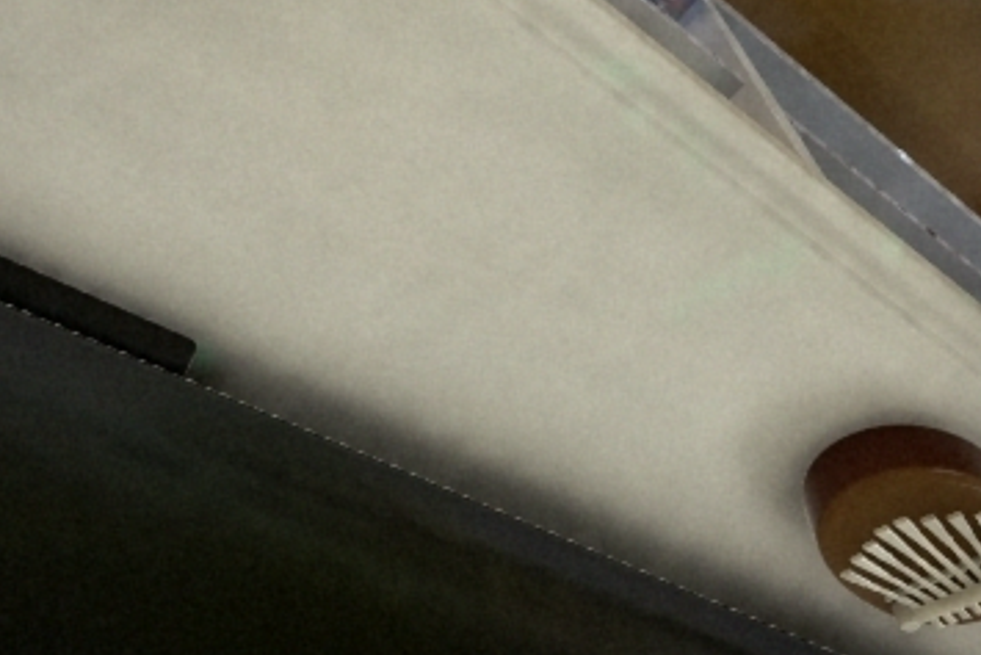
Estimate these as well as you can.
Before approaching point (802, 169), the arm must first move 6.3cm right and 2.2cm up.
In the photo, point (927, 543) is found to the right of the gripper.
The forward distance from the fingertips along the approach axis to point (802, 169) is 9.3cm.
Point (927, 543) is at a depth of 18.4cm.
